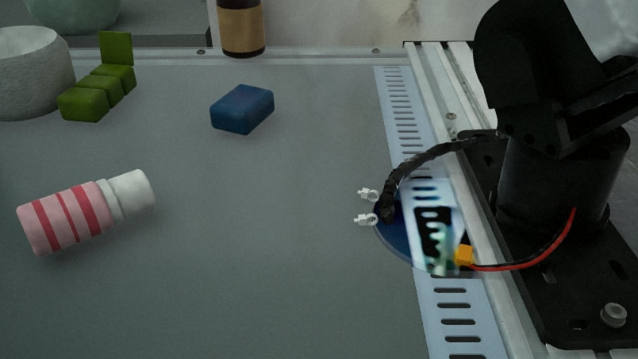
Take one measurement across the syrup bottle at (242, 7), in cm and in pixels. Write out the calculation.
Actual size ≈ 4.6 cm
Edges: (216, 10), (262, 6)
Size in pixels = √((262 - 216)² + (10 - 6)²) = 46 px
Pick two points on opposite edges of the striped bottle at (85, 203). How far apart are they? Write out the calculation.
Actual size ≈ 3.2 cm
Edges: (78, 185), (97, 235)
Size in pixels = √((97 - 78)² + (235 - 185)²) = 53 px
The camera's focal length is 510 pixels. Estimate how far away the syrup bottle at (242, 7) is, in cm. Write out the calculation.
Distance from the camera = focal length · actual size / size in pixels = 510 · 4.6 / 46 = 51.0 cm
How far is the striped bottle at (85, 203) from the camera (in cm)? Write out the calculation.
Distance from the camera = focal length · actual size / size in pixels = 510 · 3.2 / 53 = 30.8 cm
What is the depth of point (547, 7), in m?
0.24
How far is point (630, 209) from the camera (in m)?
0.35
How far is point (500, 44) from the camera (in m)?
0.26
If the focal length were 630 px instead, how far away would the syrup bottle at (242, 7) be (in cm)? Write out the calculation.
Distance from the camera = focal length · actual size / size in pixels = 630 · 4.6 / 46 = 63.0 cm
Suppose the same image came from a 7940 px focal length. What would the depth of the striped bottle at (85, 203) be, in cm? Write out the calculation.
Distance from the camera = focal length · actual size / size in pixels = 7940 · 3.2 / 53 = 479.4 cm
